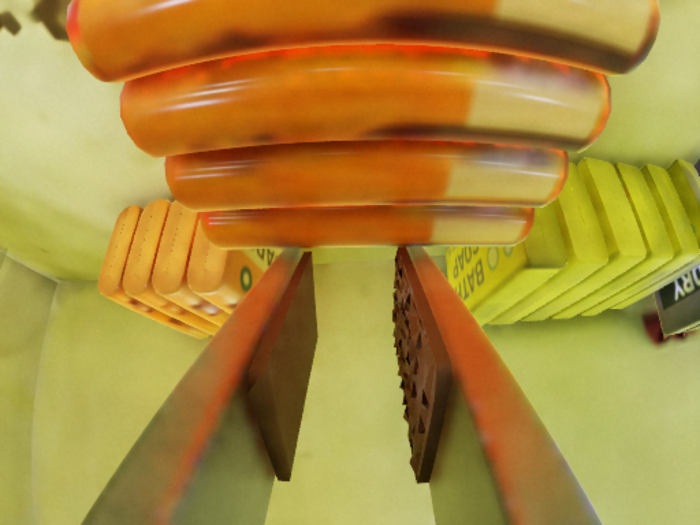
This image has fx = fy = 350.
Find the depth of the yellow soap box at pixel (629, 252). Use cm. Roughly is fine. 8 cm
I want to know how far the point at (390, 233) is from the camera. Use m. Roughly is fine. 0.07 m
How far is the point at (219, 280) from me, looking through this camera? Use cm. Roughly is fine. 10 cm
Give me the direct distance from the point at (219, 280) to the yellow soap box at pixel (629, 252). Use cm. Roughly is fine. 12 cm
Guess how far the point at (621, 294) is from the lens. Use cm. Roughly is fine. 11 cm
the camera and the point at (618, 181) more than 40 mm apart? yes
